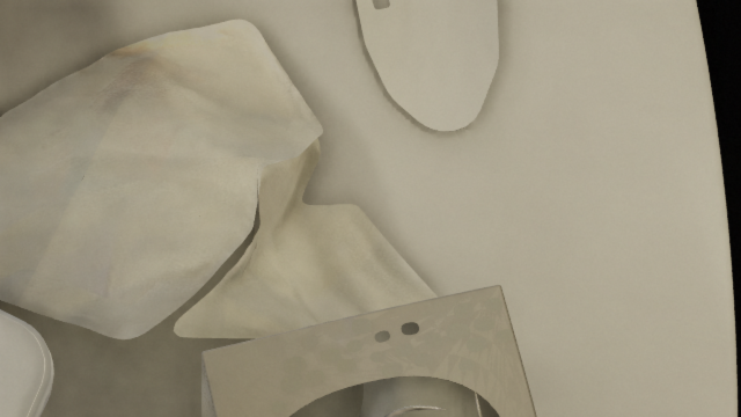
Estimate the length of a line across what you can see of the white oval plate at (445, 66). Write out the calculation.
Real size: about 5.2 cm
Endpoints: (375, 66), (497, 66)
Size in pixels = 497 - 375 = 122 px
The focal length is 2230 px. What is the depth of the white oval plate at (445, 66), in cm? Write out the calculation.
Distance = focal length * real size / size in pixels = 2230 * 5.2 / 122 = 95.0 cm
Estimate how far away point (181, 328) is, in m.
0.824
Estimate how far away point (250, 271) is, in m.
0.870
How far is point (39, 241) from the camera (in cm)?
86.6
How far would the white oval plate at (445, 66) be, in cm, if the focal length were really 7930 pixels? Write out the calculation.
Distance = focal length * real size / size in pixels = 7930 * 5.2 / 122 = 338.0 cm
